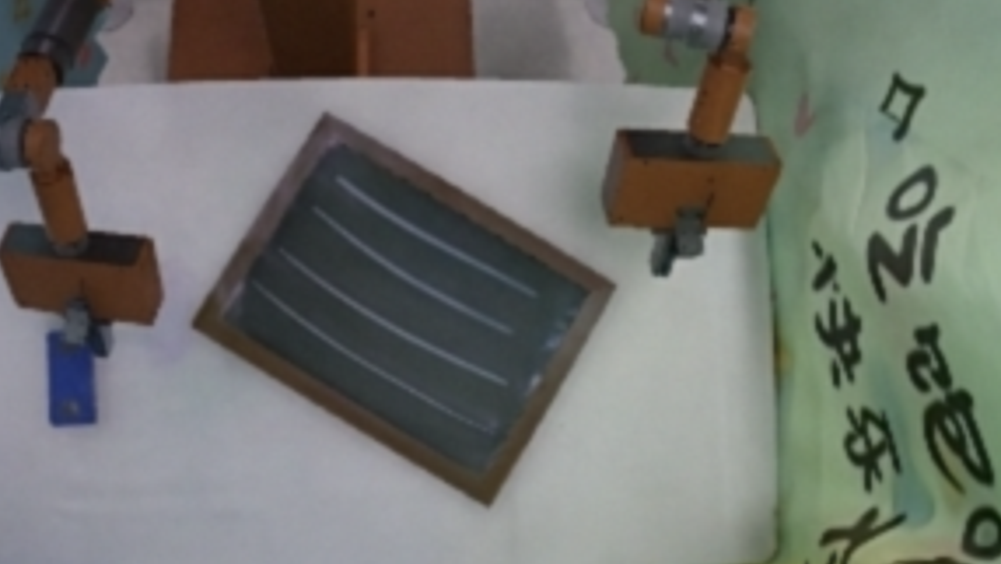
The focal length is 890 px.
For my lab report, what is the width of the chalkboard at (386, 327)?
a: 208 mm
b: 404 mm
b
Can you tell how far the chalkboard at (386, 327) is from the camera?
a: 1016 mm
b: 453 mm
c: 1520 mm
d: 678 mm
a
